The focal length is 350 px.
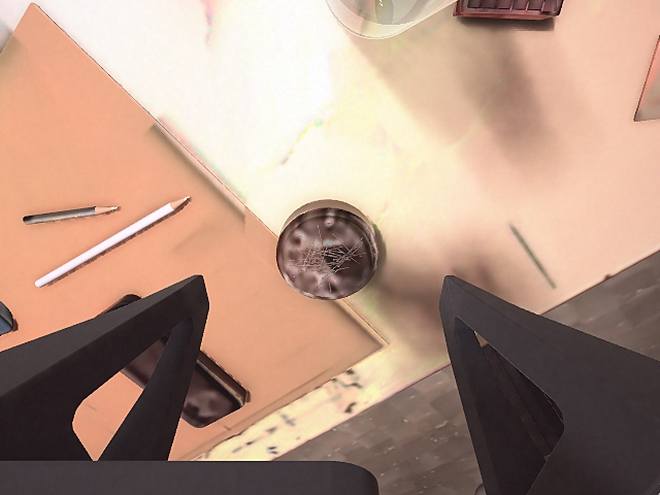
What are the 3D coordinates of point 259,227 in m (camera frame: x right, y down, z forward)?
(-0.060, -0.017, 0.297)

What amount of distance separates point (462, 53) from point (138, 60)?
0.735ft

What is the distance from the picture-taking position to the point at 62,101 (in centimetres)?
25.4

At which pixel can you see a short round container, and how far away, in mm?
(320, 234), 269 mm

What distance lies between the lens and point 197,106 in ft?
0.842

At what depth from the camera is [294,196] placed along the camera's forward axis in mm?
287

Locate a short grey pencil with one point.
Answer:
(63, 213)

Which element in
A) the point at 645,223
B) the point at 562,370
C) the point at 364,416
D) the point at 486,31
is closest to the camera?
the point at 562,370

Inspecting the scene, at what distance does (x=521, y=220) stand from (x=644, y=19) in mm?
150

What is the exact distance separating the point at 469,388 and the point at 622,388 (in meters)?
0.051

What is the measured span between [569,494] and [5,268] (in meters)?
0.424

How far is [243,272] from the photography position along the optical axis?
12.50 inches

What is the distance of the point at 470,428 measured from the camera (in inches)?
3.87

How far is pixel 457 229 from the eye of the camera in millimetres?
299

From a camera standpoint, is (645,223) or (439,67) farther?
(645,223)

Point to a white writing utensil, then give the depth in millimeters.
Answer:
(161, 210), 283 millimeters

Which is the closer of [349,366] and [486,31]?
[486,31]

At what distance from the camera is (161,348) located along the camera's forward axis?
33.9cm

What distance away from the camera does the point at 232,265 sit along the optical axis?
31.4 cm

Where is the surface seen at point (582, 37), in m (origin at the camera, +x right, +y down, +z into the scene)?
(0.169, -0.141, 0.235)
